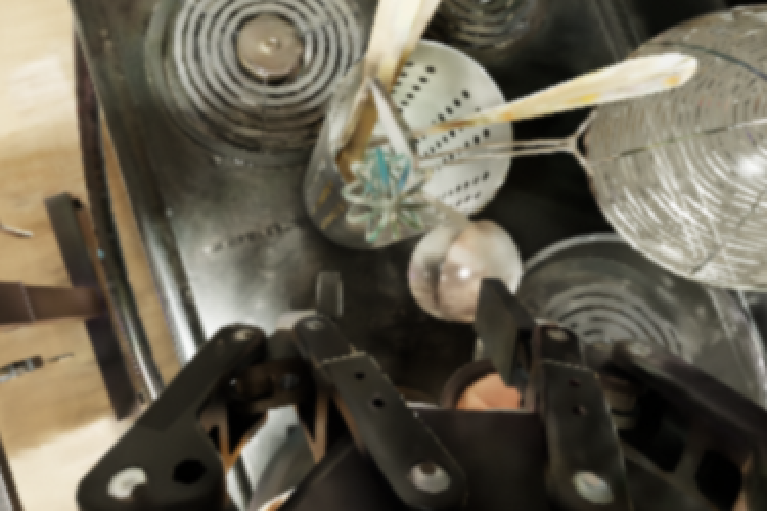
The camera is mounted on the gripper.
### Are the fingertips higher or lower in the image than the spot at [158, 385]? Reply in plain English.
In the image, the fingertips appear higher than the spot at [158, 385].

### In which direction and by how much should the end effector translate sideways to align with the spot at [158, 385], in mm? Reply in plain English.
The lateral offset of the spot at [158, 385] from the gripper fingertips is 211 millimetres left.

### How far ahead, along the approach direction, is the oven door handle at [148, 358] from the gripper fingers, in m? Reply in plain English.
In the gripper's forward direction, the gap from the tips to the oven door handle at [148, 358] measures 0.254 metres.

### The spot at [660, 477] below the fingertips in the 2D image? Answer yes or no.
Yes.

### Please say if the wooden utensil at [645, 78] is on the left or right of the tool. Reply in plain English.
Measured against the claw, the wooden utensil at [645, 78] lies right.

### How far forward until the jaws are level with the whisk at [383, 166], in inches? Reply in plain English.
The remaining forward travel before the fingers are even with the whisk at [383, 166] is 3.1 inches.

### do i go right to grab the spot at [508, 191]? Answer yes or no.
yes

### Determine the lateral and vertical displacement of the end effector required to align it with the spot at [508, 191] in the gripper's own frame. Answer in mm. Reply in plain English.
In the gripper's frame, pointing the fingers straight at the spot at [508, 191] calls for a shift of 160 millimetres right and 33 millimetres down.

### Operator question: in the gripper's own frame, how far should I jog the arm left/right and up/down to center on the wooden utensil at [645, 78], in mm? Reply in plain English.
The sideways and vertical offset from the gripper's axis to the wooden utensil at [645, 78] is 122 millimetres right and 78 millimetres up.

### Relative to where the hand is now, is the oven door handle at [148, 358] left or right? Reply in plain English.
The oven door handle at [148, 358] lies to the gripper's left.

